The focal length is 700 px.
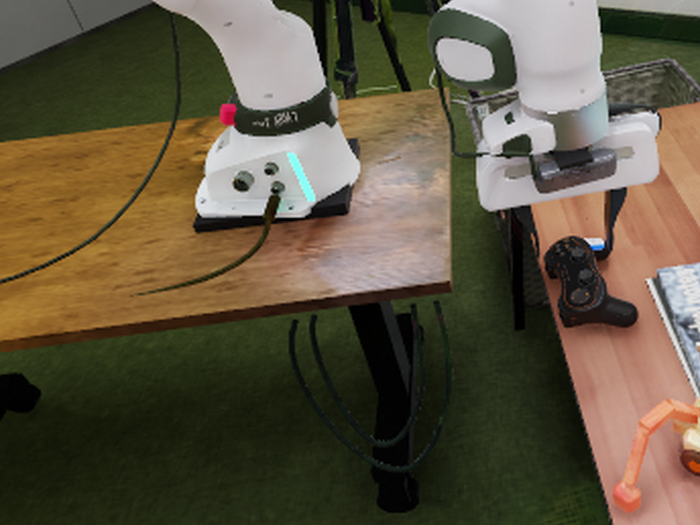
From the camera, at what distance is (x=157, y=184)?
3.681 ft

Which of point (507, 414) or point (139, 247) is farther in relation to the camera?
point (507, 414)

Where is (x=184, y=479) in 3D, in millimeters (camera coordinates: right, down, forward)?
(-280, 385, 1427)

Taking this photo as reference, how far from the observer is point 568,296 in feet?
2.650

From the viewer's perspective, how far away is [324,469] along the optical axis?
4.424 ft

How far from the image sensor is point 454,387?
139.5cm

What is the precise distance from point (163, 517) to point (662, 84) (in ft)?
4.505

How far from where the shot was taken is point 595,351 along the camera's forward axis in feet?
2.577

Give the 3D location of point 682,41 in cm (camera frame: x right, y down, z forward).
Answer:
(116.7, -77.7, 221.0)

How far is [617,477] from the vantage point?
66.7cm

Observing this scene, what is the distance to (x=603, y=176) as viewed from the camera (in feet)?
2.170

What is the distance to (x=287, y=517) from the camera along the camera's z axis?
4.259 feet

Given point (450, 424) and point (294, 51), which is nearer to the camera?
point (294, 51)

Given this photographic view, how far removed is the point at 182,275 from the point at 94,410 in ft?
2.657

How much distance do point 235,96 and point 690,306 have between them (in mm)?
639

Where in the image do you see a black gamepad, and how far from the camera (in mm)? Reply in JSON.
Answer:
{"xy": [566, 253], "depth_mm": 859}

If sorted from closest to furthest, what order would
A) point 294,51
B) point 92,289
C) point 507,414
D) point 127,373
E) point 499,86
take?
point 499,86
point 294,51
point 92,289
point 507,414
point 127,373

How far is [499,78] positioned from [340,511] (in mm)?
880
